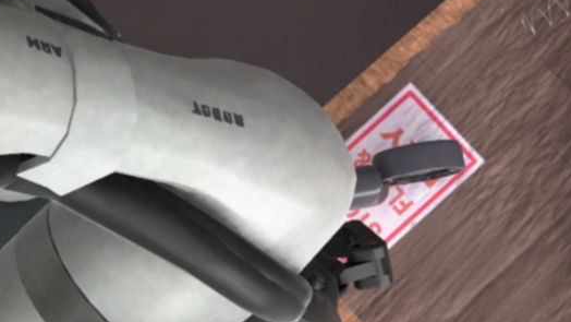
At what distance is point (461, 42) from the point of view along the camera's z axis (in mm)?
858

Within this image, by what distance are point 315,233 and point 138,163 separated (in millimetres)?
90

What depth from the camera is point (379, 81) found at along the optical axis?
34.01 inches

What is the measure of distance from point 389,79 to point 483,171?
98 millimetres

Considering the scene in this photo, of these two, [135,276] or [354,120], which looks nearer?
[135,276]

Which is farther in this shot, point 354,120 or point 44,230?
point 354,120

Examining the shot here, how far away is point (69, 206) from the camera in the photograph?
422mm

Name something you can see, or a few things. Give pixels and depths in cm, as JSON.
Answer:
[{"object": "dark grey housing tube", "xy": [434, 157], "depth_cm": 78.9}]

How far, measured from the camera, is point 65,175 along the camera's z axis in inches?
15.55

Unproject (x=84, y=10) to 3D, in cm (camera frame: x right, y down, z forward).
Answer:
(-15.8, -11.8, 90.6)

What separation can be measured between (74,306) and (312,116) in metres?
0.123

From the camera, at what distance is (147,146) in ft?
1.325

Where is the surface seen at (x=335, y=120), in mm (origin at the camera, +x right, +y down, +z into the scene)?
(37, -30, 865)

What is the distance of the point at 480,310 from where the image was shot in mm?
832

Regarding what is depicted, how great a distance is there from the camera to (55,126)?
374mm

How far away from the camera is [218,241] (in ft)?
1.418

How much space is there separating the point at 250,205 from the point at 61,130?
92mm

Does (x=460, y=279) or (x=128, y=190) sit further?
(x=460, y=279)
